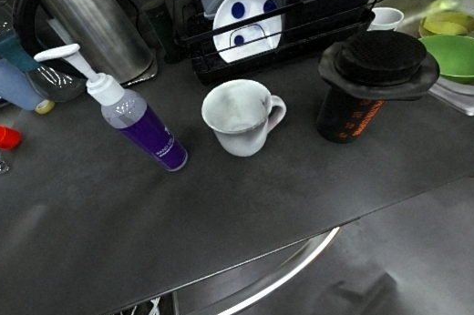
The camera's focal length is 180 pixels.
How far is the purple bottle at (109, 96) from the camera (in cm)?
21.0
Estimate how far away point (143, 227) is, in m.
0.260
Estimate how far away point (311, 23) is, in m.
0.316
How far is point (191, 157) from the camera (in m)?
0.310
